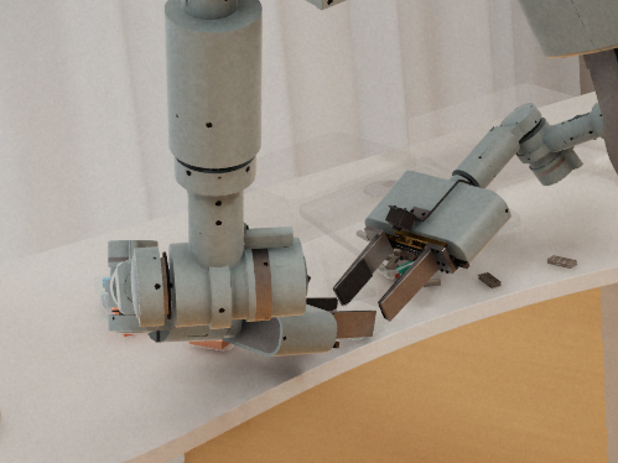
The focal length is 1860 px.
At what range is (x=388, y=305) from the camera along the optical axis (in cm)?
207.4

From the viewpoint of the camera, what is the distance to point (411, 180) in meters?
2.192

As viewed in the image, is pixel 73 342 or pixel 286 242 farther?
pixel 73 342

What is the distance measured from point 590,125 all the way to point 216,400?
55.6 centimetres

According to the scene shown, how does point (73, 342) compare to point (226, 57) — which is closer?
point (226, 57)

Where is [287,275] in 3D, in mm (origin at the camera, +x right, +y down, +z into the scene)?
(-17, 36, 1516)

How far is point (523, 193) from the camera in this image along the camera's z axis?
2457mm

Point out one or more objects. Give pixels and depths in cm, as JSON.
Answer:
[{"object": "clear container", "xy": [323, 268], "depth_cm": 214.8}]

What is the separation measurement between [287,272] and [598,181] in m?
1.042

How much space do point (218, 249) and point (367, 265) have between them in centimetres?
66.3

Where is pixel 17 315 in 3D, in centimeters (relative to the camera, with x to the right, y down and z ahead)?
(-35.1, 10.1, 224.0)

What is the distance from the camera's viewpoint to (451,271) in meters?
2.105

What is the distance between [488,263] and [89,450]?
1.954ft

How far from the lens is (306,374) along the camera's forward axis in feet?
6.611

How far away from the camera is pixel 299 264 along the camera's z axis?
1519 mm

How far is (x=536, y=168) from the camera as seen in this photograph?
2.237 meters

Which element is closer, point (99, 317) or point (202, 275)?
point (202, 275)

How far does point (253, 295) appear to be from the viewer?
1.512 m
